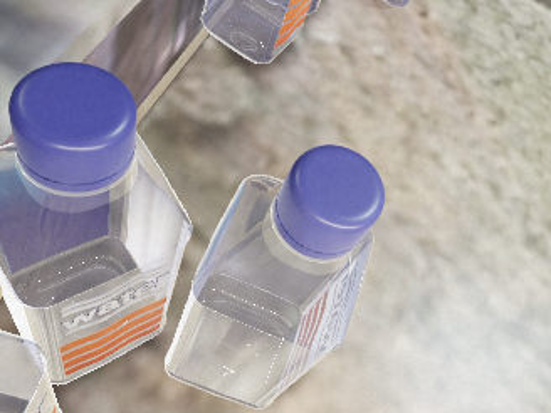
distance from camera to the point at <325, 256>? Around 18.0 centimetres.
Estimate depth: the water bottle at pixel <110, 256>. Around 19.7 centimetres.
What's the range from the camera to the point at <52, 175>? Around 16.7 centimetres.
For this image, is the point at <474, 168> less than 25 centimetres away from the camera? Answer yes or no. No.
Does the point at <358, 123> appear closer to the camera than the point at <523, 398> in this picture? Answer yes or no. No.
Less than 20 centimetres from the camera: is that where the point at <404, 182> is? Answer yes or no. No.
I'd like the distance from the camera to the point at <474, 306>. Around 37.2 centimetres.
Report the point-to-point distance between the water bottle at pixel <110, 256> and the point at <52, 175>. Around 3.9 centimetres.
